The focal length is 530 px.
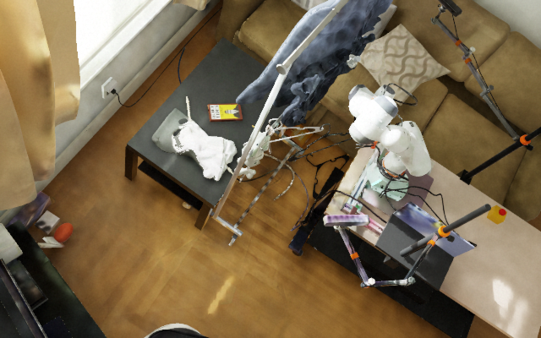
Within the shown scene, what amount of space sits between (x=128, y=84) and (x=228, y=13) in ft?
2.476

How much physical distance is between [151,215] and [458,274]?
1.688 metres

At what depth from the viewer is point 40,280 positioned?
2241mm

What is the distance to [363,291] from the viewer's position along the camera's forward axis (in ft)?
10.471

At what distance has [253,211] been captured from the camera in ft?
10.515

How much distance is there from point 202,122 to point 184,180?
0.355 metres

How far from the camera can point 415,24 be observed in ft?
10.772

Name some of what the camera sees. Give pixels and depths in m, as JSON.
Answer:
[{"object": "clothes rack", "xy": [289, 61], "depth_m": 1.665}, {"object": "white cloth", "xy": [210, 155], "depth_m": 2.705}, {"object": "book", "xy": [227, 111], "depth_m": 2.883}, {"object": "rod", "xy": [316, 128], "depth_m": 2.610}]

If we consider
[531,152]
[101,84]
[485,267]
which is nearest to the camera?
[485,267]

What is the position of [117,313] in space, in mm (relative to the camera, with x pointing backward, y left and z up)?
(-2780, 811, -762)

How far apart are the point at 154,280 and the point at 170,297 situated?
0.421ft

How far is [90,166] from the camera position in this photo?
305.1 cm

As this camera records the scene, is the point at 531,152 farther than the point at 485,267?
Yes

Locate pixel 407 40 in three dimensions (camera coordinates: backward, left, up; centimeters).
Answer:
(-310.6, -81.1, 76.1)

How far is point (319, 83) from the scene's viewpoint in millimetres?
2571

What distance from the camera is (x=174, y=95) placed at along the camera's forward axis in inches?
112.54

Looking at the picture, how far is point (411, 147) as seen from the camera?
2.172m

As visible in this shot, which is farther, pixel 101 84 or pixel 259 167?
pixel 259 167
